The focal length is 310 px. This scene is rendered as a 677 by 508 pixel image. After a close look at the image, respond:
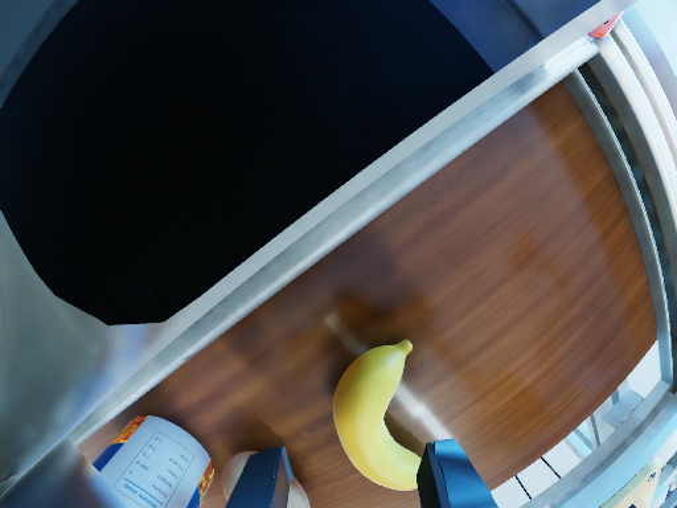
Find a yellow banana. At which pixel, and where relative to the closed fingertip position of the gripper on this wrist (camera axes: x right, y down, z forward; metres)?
(372, 439), offset (0.008, -0.002, 0.013)

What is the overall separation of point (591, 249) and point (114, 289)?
214 millimetres

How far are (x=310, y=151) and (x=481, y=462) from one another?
0.634 ft

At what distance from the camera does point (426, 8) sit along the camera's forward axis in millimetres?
70

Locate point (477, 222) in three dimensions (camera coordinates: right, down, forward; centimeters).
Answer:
(6.1, -1.4, 12.4)

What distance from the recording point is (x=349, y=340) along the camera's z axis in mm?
132

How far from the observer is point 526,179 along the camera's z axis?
0.398ft

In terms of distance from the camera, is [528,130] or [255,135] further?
[528,130]

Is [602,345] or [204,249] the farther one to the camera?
[602,345]

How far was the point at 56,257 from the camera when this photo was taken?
82 mm

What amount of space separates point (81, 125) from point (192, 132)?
51 mm

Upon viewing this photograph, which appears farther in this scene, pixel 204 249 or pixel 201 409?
pixel 201 409

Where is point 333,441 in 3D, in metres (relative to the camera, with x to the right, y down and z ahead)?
(-0.002, 0.098, 0.141)

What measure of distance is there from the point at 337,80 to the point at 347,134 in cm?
1.6

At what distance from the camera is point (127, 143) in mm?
77

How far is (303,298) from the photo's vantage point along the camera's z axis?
0.13 m

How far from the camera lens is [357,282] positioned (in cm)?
12.8

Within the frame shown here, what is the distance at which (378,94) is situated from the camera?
0.07m
